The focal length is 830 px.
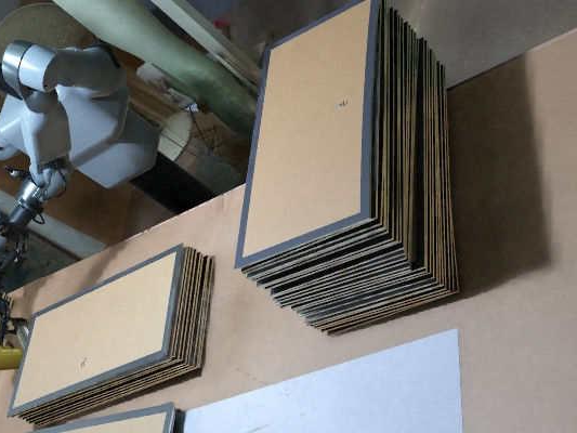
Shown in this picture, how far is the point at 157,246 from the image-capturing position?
227.2 cm

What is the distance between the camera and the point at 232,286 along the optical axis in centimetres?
196.8

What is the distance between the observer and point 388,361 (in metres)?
1.546

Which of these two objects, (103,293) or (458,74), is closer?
(103,293)

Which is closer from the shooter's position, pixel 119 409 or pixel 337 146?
pixel 337 146

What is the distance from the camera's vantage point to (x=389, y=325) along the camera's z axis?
1.590 m

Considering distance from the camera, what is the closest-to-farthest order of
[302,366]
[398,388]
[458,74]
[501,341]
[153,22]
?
[501,341]
[398,388]
[302,366]
[153,22]
[458,74]

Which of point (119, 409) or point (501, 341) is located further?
point (119, 409)

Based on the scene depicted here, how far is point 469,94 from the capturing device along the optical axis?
176.9cm

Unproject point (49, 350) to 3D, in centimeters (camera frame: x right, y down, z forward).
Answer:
(-61.9, 34.6, 215.6)

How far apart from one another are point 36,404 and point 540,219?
1.308 metres

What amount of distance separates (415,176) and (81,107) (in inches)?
38.74

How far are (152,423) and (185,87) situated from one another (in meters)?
1.437

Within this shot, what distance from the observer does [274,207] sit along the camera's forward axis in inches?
60.24

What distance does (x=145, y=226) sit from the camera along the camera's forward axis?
422.0 cm

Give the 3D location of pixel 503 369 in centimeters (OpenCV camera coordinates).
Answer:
(35.9, 25.5, 137.8)

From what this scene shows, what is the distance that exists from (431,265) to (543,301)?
0.203 metres

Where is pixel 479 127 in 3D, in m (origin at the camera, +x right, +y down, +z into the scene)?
(0.392, -0.184, 1.701)

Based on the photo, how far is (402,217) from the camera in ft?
4.741

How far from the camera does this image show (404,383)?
1.496m

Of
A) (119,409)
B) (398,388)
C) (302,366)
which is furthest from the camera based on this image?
(119,409)

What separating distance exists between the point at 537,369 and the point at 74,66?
3.951ft

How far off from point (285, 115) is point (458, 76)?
176.0 cm
